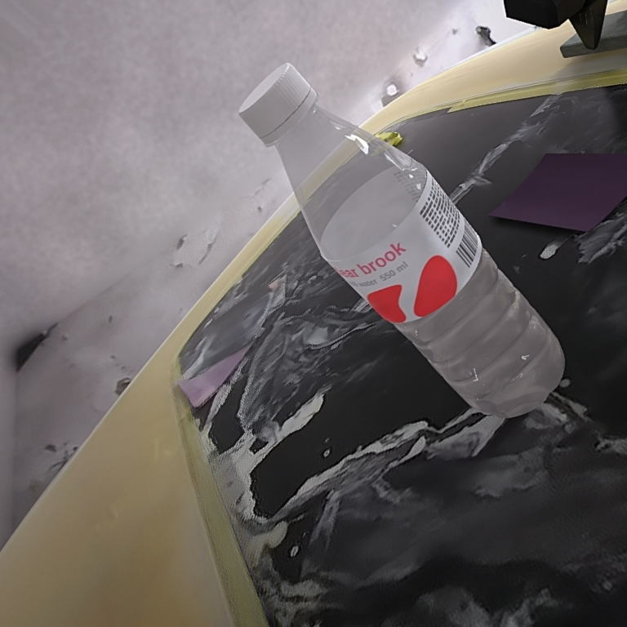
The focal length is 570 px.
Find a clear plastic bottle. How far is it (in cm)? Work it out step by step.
Pixel: (455, 299)
Edge pixels: (370, 305), (462, 215)
Apparent size = sqrt((462 - 370)**2 + (305 - 215)**2) = 129 px
True size ~ 6.2 cm
Distance = focal length * true size / apparent size = 570 * 6.2 / 129 = 27.4 cm
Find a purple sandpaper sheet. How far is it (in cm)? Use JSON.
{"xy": [589, 179], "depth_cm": 42.2}
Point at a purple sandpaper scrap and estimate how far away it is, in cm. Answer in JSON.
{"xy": [215, 378], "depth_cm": 66.7}
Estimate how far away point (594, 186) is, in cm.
41.2
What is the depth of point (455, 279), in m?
0.27
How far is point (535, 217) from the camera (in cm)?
43.1
